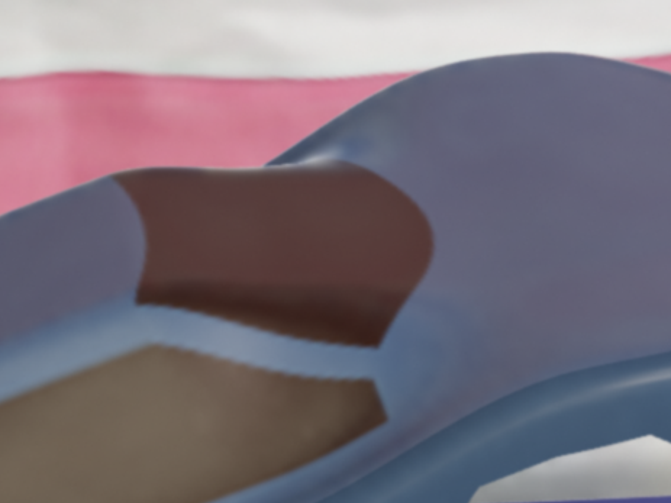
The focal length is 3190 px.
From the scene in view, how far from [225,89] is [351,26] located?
0.118ft

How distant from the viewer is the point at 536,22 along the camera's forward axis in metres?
0.767

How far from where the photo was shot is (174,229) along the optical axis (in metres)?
0.536

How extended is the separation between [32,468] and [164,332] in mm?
31

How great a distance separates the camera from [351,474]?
1.665 feet

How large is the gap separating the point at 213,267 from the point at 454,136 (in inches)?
2.59

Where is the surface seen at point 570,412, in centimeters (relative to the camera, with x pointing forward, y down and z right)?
(50.0, 2.5, 3.7)

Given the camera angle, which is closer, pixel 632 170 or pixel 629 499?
pixel 632 170

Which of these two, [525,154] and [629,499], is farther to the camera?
[629,499]

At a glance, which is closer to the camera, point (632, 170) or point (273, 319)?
point (273, 319)

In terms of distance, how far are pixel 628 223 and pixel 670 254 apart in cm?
1.2

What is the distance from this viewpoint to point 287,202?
550 mm

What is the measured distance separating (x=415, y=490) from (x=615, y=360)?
3.8 centimetres

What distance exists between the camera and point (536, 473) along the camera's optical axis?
2.777 ft

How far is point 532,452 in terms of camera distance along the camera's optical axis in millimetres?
502

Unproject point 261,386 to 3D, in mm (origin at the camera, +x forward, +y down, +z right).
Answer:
(516, 22, -12)

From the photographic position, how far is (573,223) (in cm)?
54.2

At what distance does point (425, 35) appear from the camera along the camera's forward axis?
760mm

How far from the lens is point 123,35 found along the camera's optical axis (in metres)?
0.772

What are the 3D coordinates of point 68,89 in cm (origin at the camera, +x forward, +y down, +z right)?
(78.1, -4.0, -6.5)

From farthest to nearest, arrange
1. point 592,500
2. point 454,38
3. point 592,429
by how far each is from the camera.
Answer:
point 592,500 > point 454,38 > point 592,429

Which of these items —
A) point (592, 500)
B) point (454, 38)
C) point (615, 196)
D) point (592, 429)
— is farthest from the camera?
point (592, 500)

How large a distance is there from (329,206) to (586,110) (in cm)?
5.6
